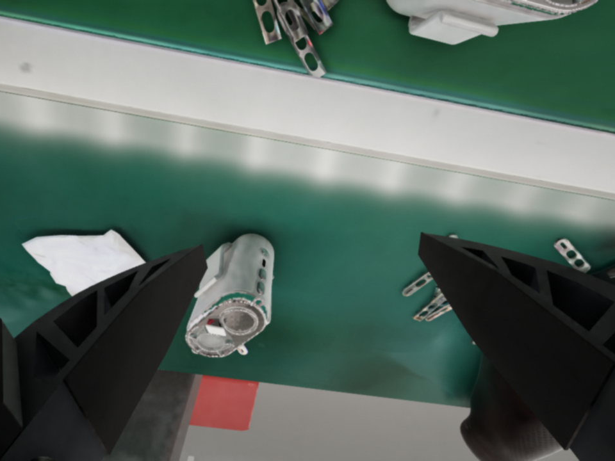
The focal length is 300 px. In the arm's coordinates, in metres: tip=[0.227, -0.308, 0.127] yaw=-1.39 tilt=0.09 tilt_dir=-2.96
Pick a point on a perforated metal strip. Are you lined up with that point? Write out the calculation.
Perforated metal strip: pixel (557, 246)
Where the gripper would land: (302, 167)
Gap right in the image ≈ 0.211 m
Gap up in the image ≈ -0.084 m
Image right, in the arm's axes = (cos(yaw), sin(yaw)) = (cos(-1.39), sin(-1.39)) = (0.180, -0.984)
Image up, in the arm's axes = (-sin(yaw), cos(yaw)) = (0.984, 0.180)
Move = gap right × image right + gap up × image up = 0.211 × (0.180, -0.984) + (-0.084) × (0.984, 0.180) = (-0.045, -0.223) m
Target = tip + move = (0.227, -0.308) + (-0.045, -0.223) = (0.182, -0.531) m
Length of the move = √((-0.045)² + (-0.223)²) = 0.227 m
Lined up (within 0.02 m)? 0.227 ≥ 0.02, so no
